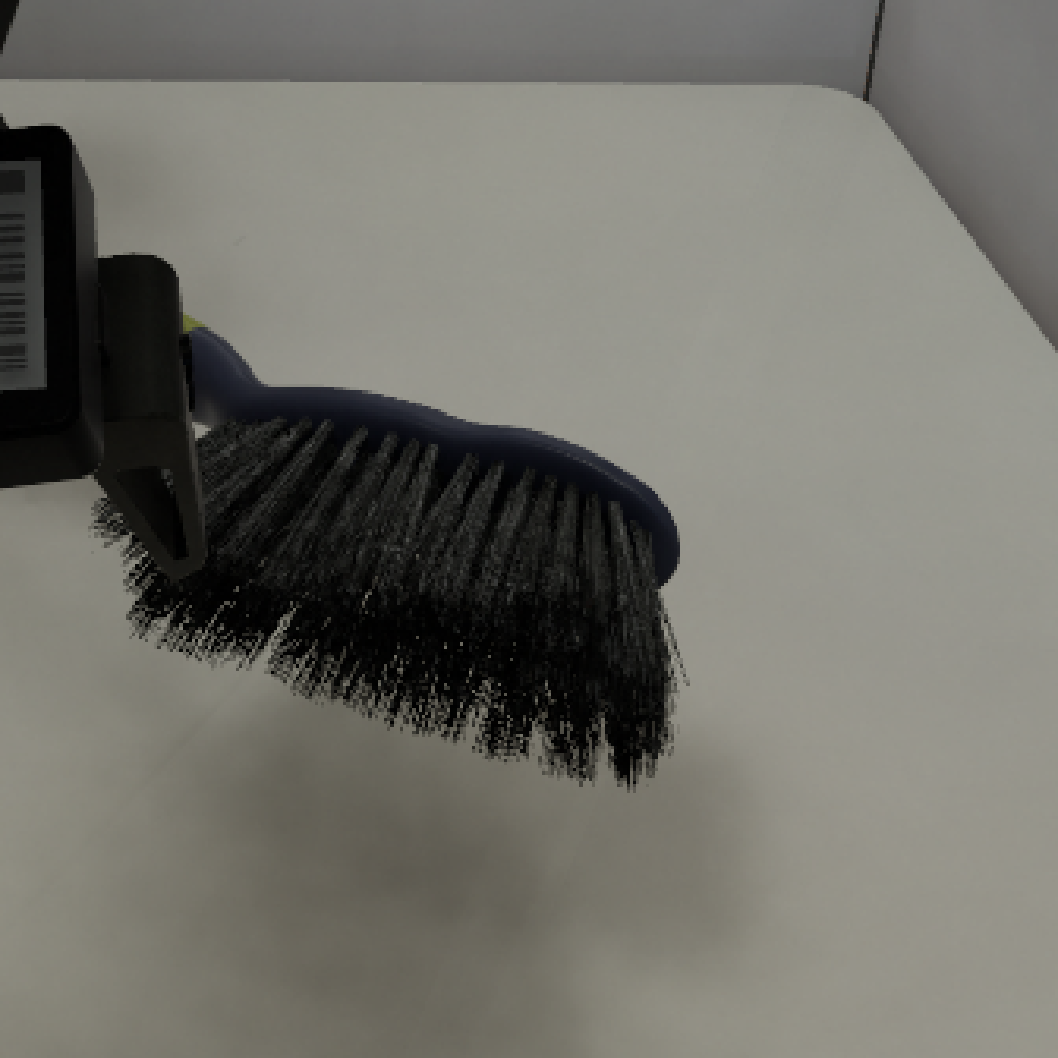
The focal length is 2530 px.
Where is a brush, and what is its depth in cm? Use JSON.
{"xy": [517, 555], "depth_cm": 57.2}
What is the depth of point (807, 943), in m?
0.667
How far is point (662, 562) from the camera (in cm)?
61.1
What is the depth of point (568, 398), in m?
0.885
